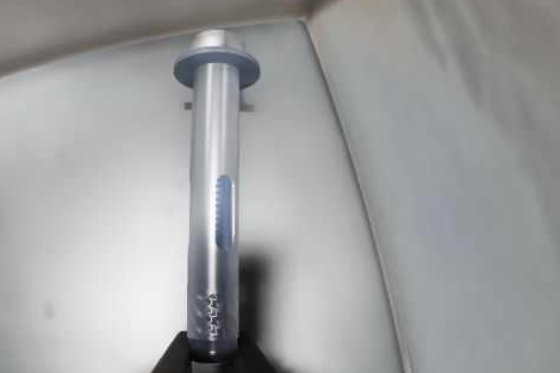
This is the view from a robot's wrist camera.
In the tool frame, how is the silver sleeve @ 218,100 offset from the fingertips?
4 millimetres to the right; 62 millimetres up; 21 millimetres forward
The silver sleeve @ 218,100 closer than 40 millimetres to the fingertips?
no
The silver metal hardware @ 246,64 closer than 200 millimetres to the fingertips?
yes
